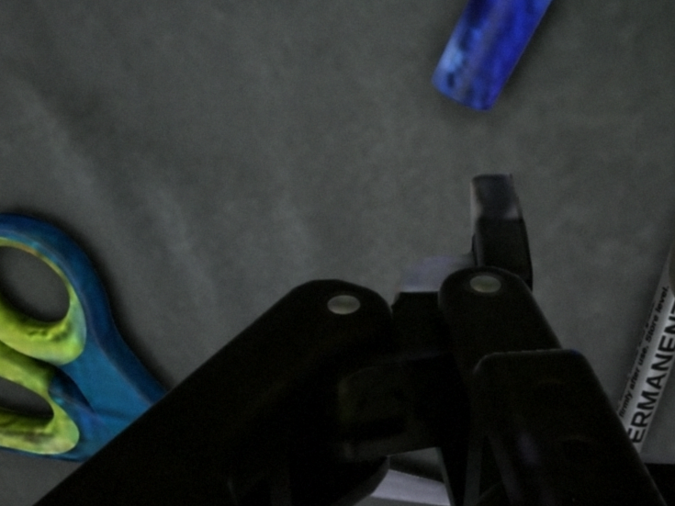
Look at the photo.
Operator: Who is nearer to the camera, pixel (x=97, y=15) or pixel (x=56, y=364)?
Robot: Pixel (x=97, y=15).
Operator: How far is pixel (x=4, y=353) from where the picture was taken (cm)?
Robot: 30.7cm.
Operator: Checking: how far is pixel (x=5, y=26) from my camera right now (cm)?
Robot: 27.0cm.
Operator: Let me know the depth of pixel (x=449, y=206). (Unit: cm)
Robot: 26.9cm.
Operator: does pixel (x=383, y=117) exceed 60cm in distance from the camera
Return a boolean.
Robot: False
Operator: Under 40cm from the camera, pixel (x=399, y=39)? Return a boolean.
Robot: True
